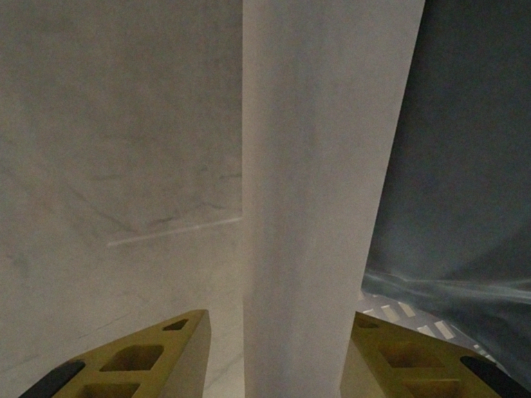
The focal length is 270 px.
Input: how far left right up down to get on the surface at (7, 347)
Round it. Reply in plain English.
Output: Roughly 13 centimetres to the left and 5 centimetres down.
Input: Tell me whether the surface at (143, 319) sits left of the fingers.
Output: Yep.
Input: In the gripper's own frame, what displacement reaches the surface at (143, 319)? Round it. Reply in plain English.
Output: In gripper coordinates, the offset from the fingertips to the surface at (143, 319) is 7 centimetres to the left, 5 centimetres down and 4 centimetres forward.
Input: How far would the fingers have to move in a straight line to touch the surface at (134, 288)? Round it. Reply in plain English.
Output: 9 centimetres.
